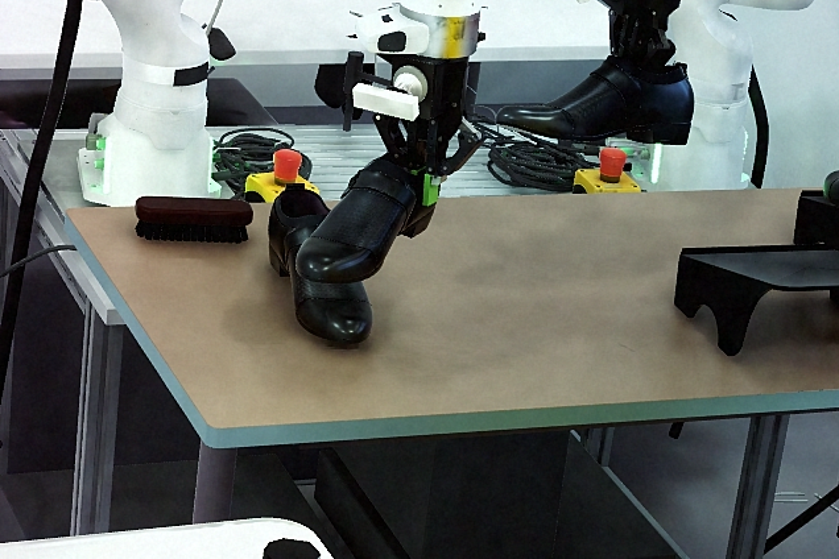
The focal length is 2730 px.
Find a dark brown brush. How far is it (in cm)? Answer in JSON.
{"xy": [187, 220], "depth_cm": 324.2}
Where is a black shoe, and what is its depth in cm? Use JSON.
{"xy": [360, 207], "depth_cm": 296.9}
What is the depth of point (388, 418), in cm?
289.1
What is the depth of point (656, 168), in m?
3.923
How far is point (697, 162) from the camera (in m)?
3.902
